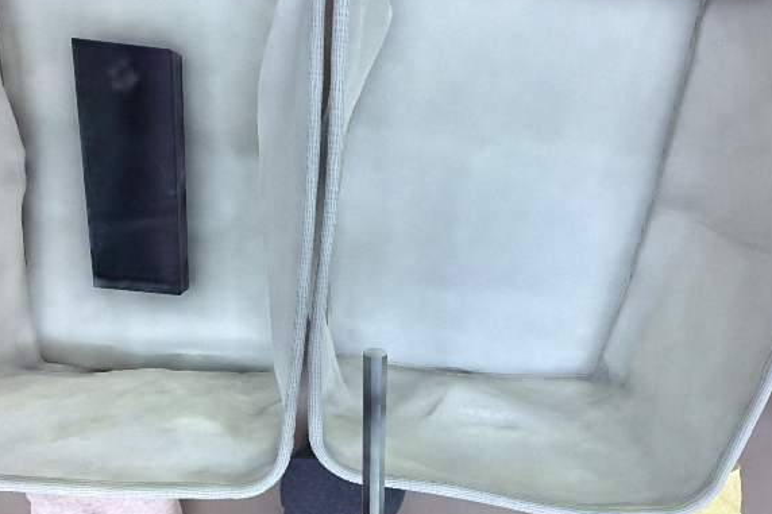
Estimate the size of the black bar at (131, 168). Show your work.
Physical span ≈ 15.1 cm
Endpoints: (126, 44), (136, 291)
Span in pixels = √((136 − 126)² + (291 − 44)²) = 247 px
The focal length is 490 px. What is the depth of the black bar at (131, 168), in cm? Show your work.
Depth = focal length × physical span ÷ span in pixels = 490 × 15.1 ÷ 247 = 30.0 cm
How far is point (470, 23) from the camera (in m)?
0.305
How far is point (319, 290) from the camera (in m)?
0.227
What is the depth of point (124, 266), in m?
0.329
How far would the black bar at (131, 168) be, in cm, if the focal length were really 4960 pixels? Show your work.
Depth = focal length × physical span ÷ span in pixels = 4960 × 15.1 ÷ 247 = 303.2 cm
